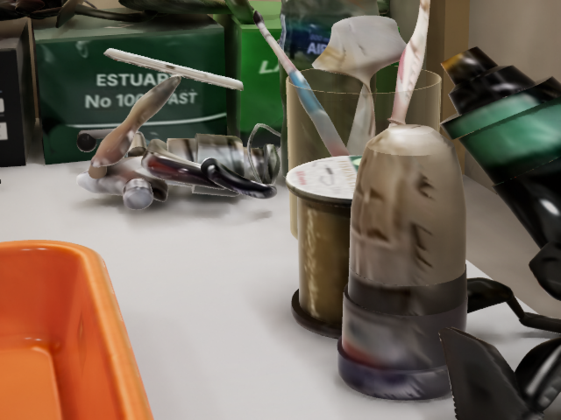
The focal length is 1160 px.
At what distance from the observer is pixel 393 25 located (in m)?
0.63

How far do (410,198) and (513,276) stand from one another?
18.3 centimetres

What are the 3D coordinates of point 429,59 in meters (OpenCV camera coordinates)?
(0.101, -0.102, 0.784)

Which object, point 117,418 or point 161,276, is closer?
point 117,418

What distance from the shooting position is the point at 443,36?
2.484 feet

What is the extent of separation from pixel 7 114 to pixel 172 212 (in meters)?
0.17

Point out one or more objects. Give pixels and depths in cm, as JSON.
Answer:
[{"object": "toothbrush", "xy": [411, 62], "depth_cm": 63.1}, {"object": "white spatula", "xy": [378, 44], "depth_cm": 62.9}, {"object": "fishing reel", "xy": [227, 172], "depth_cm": 67.1}, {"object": "small bottle", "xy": [385, 322], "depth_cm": 45.1}]

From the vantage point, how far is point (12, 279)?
507 millimetres

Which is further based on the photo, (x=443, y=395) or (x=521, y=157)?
(x=443, y=395)

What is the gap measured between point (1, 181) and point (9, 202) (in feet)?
0.17

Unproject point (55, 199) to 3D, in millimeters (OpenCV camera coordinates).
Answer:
(-142, -7, 735)

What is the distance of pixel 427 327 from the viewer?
45.0cm

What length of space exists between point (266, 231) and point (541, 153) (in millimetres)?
261

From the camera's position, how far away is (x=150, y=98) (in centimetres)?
67.9

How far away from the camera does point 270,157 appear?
71.9 centimetres

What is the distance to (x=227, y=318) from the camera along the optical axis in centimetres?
54.2

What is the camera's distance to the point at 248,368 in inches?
19.27

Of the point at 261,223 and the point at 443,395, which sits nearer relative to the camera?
the point at 443,395
